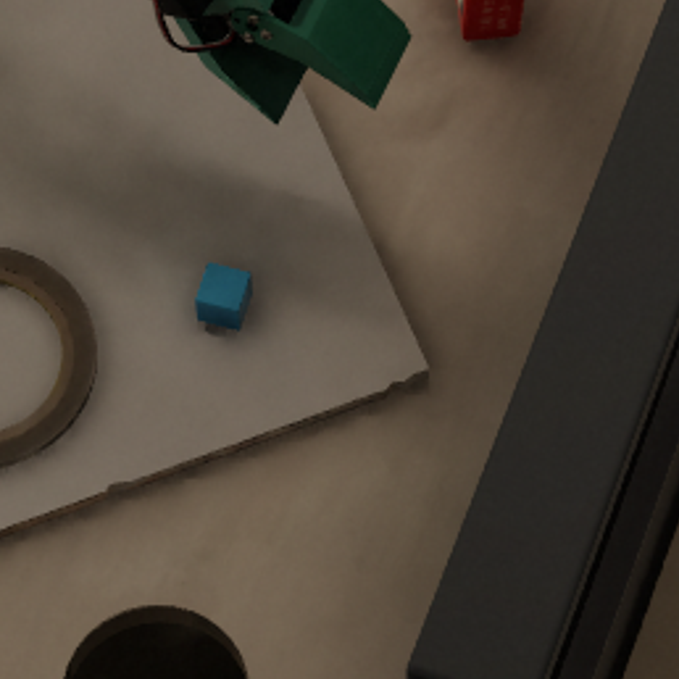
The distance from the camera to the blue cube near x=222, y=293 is 1.65 m.
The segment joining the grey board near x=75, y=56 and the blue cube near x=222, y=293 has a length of 0.15 m.
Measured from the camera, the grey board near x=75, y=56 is 1.73 m away.
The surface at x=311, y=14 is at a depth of 1.56 m.
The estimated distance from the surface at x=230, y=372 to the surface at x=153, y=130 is 0.13 m.
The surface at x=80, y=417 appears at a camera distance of 1.65 m.
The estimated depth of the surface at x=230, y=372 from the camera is 1.66 m.
